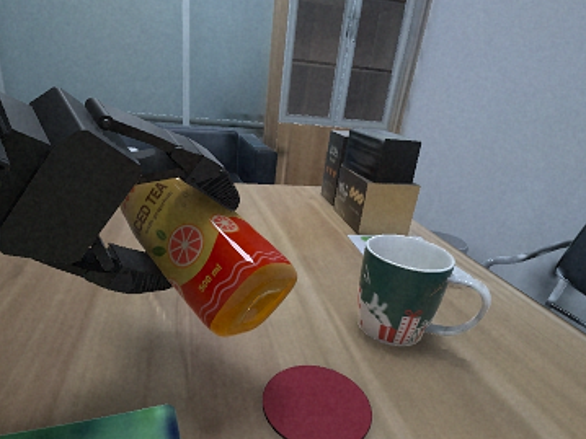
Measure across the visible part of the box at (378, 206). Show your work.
Actual size ≈ 16.3 cm
Edge pixels: (336, 196), (412, 215)
Size in the image = √((412 - 336)² + (215 - 196)²) = 78 px
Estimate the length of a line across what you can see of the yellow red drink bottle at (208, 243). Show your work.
Actual size ≈ 7.1 cm
Edge pixels: (169, 283), (238, 215)
Size in the image = √((238 - 169)² + (283 - 215)²) = 97 px
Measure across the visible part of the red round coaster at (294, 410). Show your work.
Actual size ≈ 9.1 cm
Edge pixels: (263, 409), (371, 409)
Size in the image = 371 - 263 = 108 px
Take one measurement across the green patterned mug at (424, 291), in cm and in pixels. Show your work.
Actual size ≈ 10.1 cm
Edge pixels: (424, 241), (424, 332)
Size in the image = 332 - 241 = 91 px
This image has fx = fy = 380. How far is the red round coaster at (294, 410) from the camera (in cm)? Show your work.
Depth = focal length × actual size / size in the image = 380 × 9.1 / 108 = 32.0 cm
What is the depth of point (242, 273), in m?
0.25
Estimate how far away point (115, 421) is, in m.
0.26
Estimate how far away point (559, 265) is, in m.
1.34
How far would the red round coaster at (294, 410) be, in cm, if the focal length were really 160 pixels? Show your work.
Depth = focal length × actual size / size in the image = 160 × 9.1 / 108 = 13.5 cm
